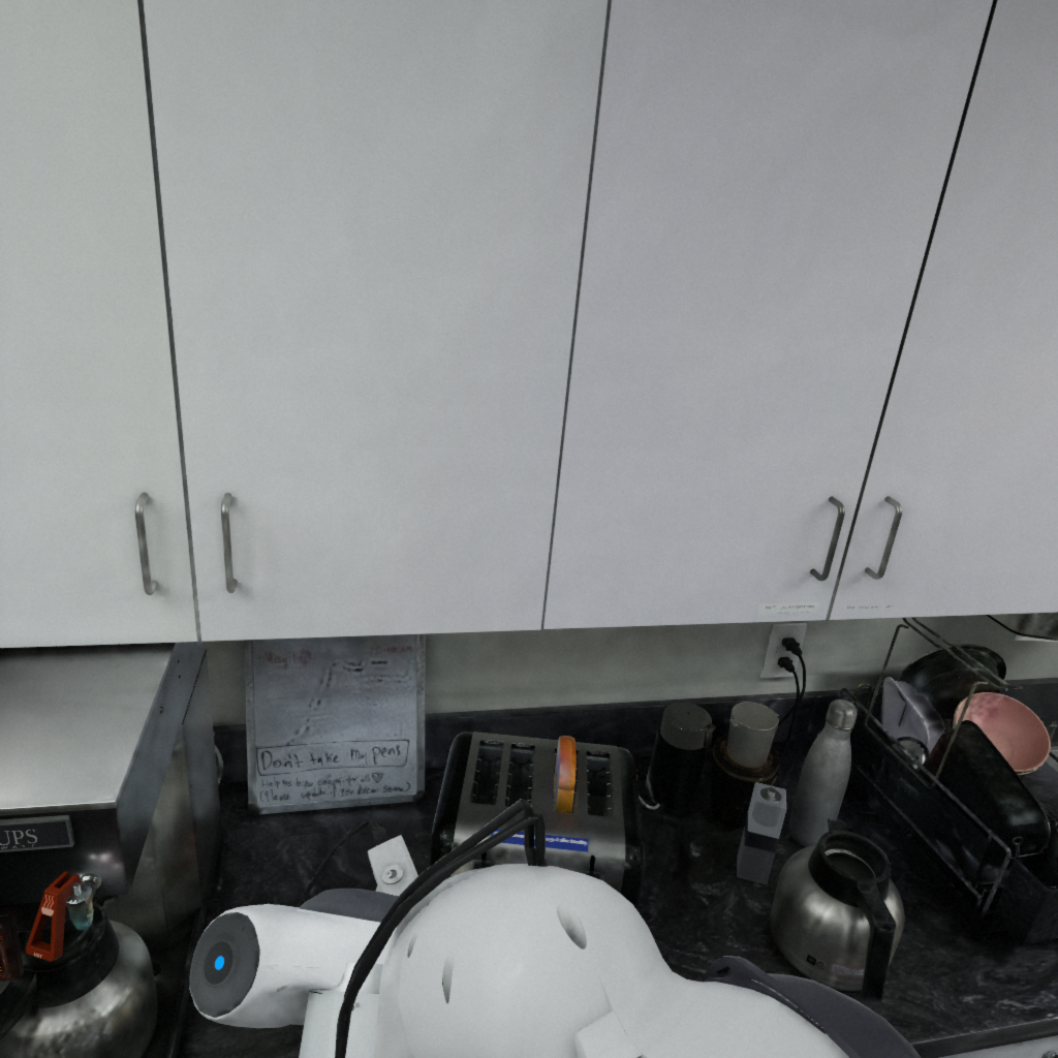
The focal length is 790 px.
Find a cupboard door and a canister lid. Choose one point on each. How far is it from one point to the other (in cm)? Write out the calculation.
Cupboard door: at (359, 198), depth ≈ 74.1 cm
Canister lid: at (676, 720), depth ≈ 130.6 cm
Gap in the image plane ≈ 74.6 cm
Depth gap = 130.6 − 74.1 = 56.5 cm
Distance = √(gap in the image plane² + depth gap²) = √(74.6² + 56.5²) = 93.6 cm
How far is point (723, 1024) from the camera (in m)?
0.315
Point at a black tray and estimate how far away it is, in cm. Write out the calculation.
Position in the image: (1012, 816)
Opposite edges: (973, 813), (1015, 772)
Apparent span = √((1015 − 973)² + (813 − 772)²) = 59 px
Real span ≈ 8.5 cm
Distance from the camera = focal length × real span ÷ apparent span = 790 × 8.5 ÷ 59 = 113.8 cm
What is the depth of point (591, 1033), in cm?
31.5
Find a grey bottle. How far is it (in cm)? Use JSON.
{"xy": [827, 782], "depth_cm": 124.1}
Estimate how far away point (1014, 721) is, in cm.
137.8
